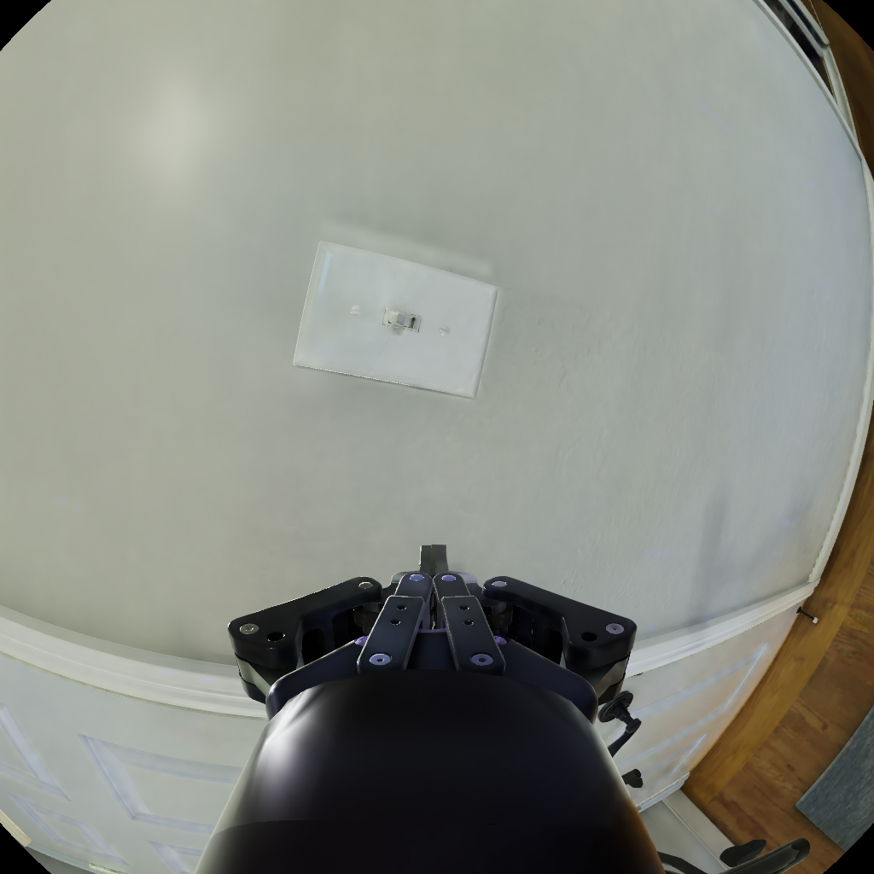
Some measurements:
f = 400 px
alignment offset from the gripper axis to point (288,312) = Left: 0.092 meters, then up: 0.135 meters
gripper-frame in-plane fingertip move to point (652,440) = Right: 0.212 meters, then up: 0.041 meters
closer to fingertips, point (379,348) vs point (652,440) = Point (379,348)
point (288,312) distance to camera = 0.233 meters
